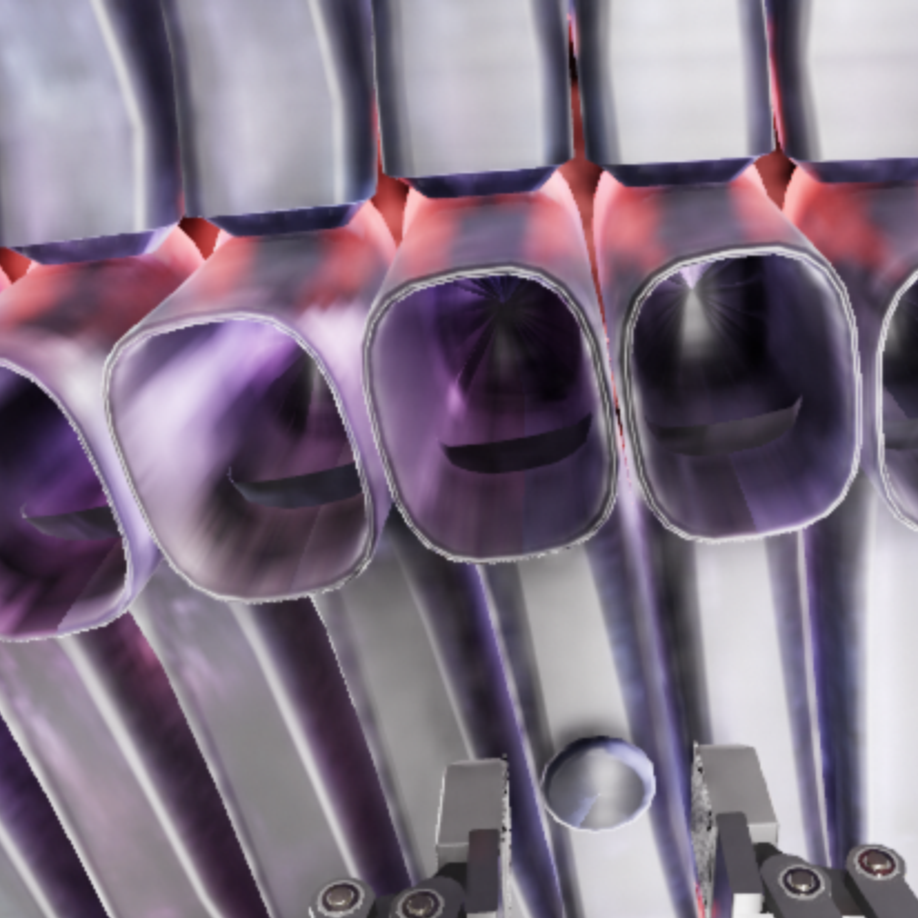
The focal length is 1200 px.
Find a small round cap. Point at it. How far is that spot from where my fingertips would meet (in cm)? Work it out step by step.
Where the fingertips would meet: pixel (600, 783), depth: about 17.5 cm
Small round cap: pixel (592, 781), depth: about 18.0 cm
Ahead = object depth - fingertip depth = 18.0 - 17.5 = 0.5 cm
Right of the fingertips: about -0.1 cm
Down from the fingertips: about 0.1 cm
Straight-line distance = sqrt(ahead^2 + right^2 + down^2) = sqrt(0.5^2 + (-0.1)^2 + 0.1^2) = 0.5 cm
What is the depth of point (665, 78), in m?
0.139
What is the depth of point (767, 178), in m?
0.166
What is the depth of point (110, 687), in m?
0.172
